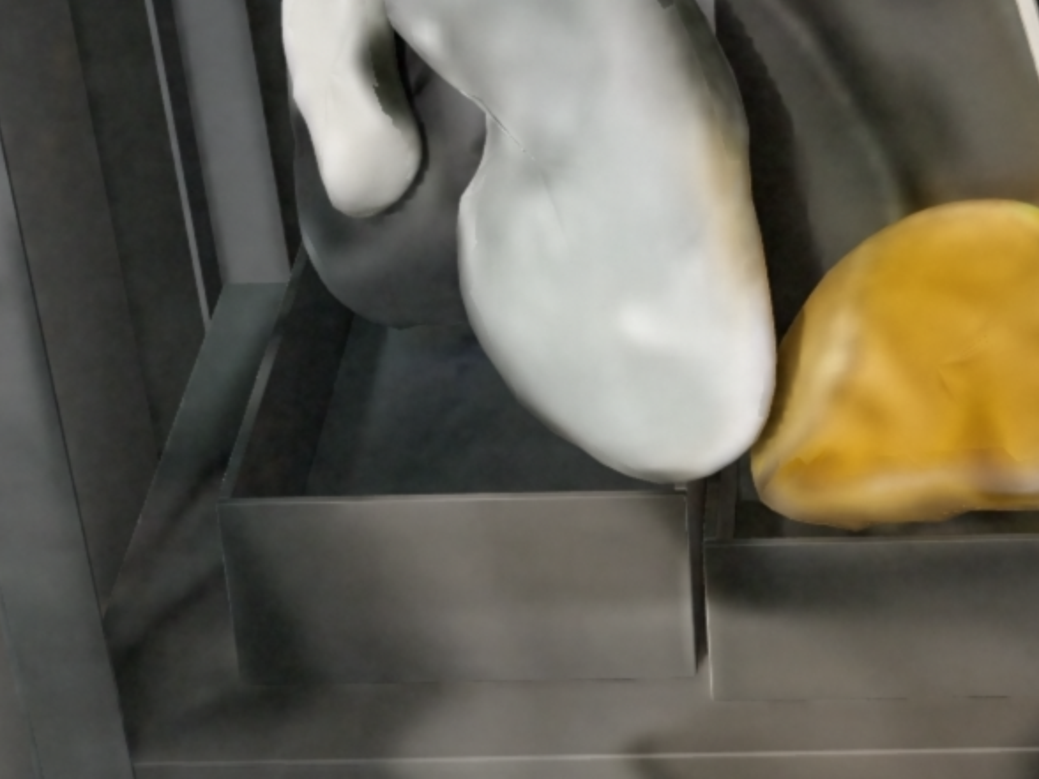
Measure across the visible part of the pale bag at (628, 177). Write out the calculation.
True size: about 9.3 cm
Edges: (457, 223), (748, 146)
Size in pixels = sqrt((748 - 457)^2 + (223 - 146)^2) = 301 px
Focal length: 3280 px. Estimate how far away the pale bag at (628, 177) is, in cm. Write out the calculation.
Depth = focal length * true size / size in pixels = 3280 * 9.3 / 301 = 101.3 cm
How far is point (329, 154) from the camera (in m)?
1.01
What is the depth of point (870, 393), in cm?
100.0
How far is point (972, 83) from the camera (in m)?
1.04
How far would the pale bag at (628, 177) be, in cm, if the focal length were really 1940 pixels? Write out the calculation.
Depth = focal length * true size / size in pixels = 1940 * 9.3 / 301 = 59.9 cm
